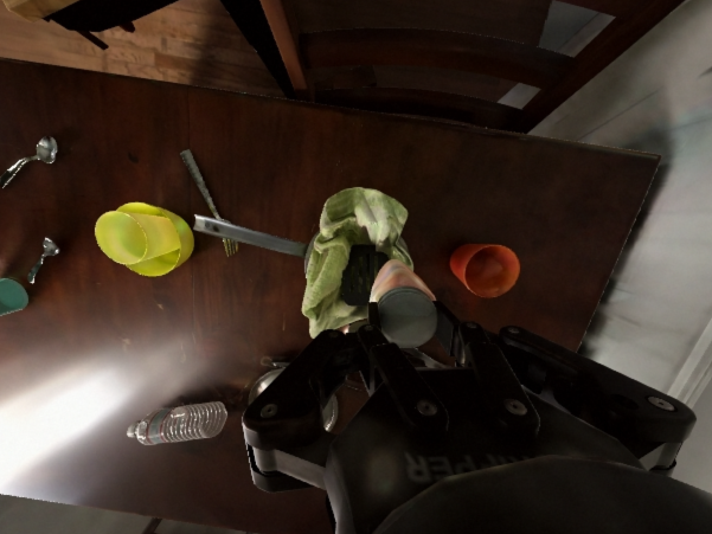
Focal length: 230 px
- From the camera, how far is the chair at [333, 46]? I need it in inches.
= 12.4
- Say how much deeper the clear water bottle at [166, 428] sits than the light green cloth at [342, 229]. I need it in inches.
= 5.1
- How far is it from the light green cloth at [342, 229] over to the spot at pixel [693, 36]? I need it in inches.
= 25.1
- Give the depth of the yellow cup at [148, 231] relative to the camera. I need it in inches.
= 13.1
